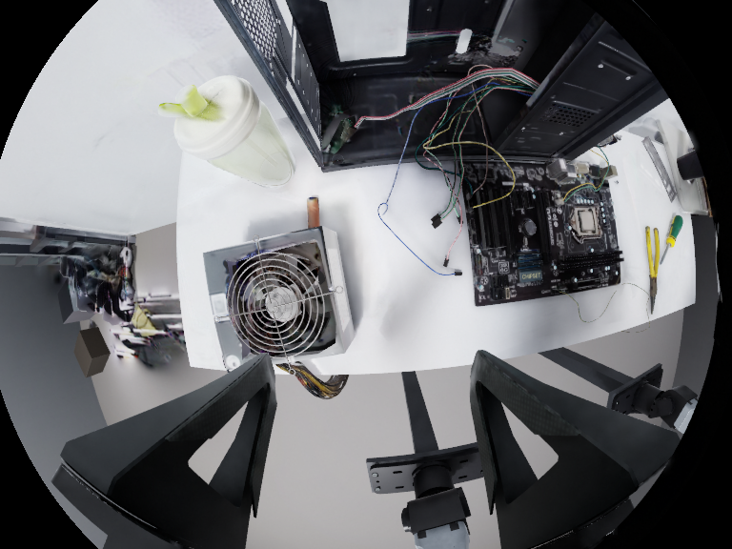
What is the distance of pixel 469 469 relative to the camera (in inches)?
13.26

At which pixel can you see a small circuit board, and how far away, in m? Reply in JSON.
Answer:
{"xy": [340, 138], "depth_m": 0.347}

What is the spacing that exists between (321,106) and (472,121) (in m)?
0.235

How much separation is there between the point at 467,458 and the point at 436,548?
18.9 centimetres

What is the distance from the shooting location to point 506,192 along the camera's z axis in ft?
1.059

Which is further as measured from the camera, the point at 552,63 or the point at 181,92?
the point at 552,63

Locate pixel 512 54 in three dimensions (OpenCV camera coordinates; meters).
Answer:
(0.230, -0.345, 0.267)

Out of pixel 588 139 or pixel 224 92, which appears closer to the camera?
pixel 224 92

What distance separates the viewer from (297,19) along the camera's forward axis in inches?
8.28

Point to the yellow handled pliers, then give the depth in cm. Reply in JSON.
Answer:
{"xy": [653, 284], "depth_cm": 30.5}

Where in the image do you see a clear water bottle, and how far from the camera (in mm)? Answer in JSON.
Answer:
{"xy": [270, 149], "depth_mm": 252}

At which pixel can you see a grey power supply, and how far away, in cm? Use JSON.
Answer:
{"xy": [306, 282], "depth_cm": 29.5}

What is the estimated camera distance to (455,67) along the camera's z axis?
0.320m

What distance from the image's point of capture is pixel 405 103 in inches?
13.54

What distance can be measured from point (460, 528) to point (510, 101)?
614 mm

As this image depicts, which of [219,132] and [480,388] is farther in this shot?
[219,132]

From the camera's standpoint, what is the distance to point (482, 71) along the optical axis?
0.203 m

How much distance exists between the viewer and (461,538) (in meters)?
0.173

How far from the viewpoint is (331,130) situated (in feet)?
1.154

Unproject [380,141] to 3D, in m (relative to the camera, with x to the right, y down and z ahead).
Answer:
(0.021, -0.191, 0.348)
